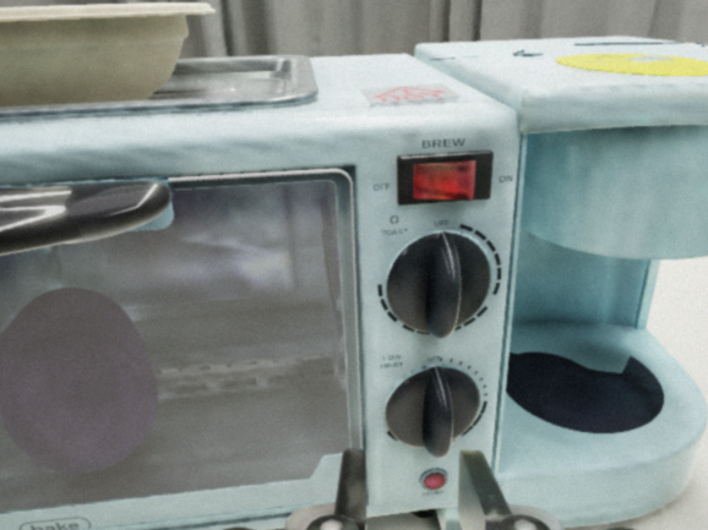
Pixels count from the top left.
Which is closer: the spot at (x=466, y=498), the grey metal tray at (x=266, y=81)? The spot at (x=466, y=498)
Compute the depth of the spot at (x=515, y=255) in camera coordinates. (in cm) Approx. 19.7cm
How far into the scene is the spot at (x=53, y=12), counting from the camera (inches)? Approx. 6.9in
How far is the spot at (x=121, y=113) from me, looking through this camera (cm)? Approx. 18.7cm
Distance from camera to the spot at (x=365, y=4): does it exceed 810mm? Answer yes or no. Yes
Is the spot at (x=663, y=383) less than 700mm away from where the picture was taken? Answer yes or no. Yes
